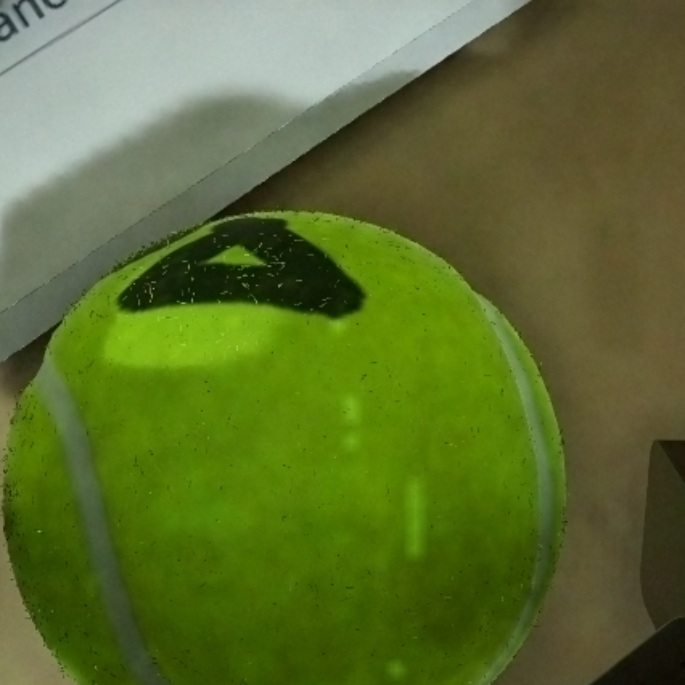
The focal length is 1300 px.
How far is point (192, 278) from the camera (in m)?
0.137
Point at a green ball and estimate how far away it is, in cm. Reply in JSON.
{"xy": [166, 465], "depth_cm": 12.7}
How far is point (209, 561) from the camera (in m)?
0.126
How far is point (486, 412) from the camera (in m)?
0.135
